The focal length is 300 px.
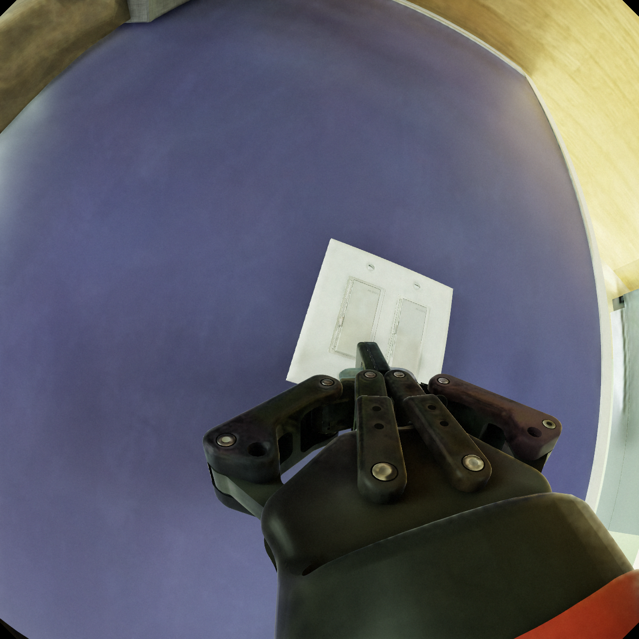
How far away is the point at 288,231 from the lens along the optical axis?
25.1cm

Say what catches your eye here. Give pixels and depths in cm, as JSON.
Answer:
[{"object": "rocker", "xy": [403, 338], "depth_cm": 24.3}, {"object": "light switch", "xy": [321, 354], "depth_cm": 22.7}]

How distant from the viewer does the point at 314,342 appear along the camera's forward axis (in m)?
0.228

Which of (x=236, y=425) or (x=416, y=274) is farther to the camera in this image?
(x=416, y=274)

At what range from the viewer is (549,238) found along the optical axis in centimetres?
36.9

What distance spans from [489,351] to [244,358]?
23.7cm

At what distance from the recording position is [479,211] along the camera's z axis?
326 millimetres

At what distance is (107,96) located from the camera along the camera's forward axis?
243 mm

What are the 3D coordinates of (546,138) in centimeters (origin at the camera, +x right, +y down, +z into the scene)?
(56.2, -44.8, 50.5)

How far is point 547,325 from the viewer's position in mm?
315

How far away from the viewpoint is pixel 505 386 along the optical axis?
272mm

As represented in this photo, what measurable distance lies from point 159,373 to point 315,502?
17.7 centimetres

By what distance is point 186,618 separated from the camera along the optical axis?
14.5 cm

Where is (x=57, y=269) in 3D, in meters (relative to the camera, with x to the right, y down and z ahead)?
(-0.226, -0.043, 0.191)

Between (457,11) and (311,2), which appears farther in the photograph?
(457,11)

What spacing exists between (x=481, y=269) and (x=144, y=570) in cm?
43.2

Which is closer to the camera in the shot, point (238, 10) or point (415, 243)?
point (415, 243)

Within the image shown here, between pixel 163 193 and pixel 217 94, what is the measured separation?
0.163 m
